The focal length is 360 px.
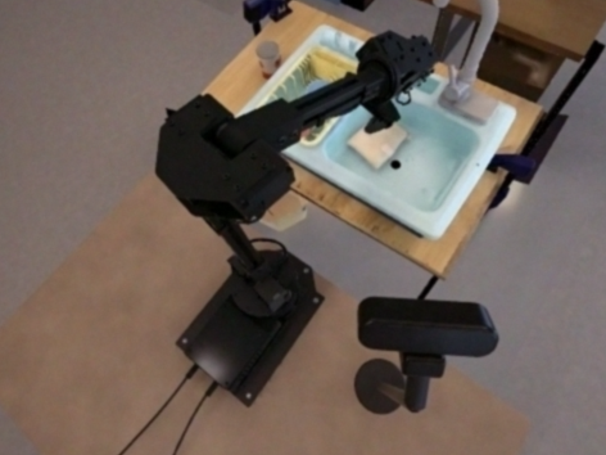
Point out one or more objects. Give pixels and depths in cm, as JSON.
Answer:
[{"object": "yellow dish rack", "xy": [322, 64], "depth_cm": 64.3}, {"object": "toy faucet spout", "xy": [469, 71], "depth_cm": 51.9}, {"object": "beige rectangular packet", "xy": [383, 143], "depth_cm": 61.2}]

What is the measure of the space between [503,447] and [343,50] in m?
0.670

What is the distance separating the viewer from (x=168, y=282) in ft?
2.121

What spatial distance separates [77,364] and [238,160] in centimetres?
55.7

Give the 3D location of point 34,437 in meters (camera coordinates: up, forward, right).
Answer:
(-0.325, 0.580, -0.417)

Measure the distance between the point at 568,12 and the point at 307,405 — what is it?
2.651 feet

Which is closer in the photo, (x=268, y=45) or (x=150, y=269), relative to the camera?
(x=150, y=269)

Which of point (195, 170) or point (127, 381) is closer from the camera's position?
point (195, 170)

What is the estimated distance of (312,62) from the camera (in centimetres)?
65.4

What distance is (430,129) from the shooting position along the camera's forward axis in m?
0.612

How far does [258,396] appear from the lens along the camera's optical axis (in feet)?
1.846

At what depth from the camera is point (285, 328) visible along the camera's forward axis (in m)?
0.587

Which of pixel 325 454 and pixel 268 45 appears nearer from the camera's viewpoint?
pixel 325 454

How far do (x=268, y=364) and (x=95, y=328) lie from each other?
310mm

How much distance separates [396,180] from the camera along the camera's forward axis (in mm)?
607

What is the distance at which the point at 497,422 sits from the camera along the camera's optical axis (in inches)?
20.20

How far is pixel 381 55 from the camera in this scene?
348 millimetres

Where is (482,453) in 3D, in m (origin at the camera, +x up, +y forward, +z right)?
(-0.313, 0.502, 0.249)
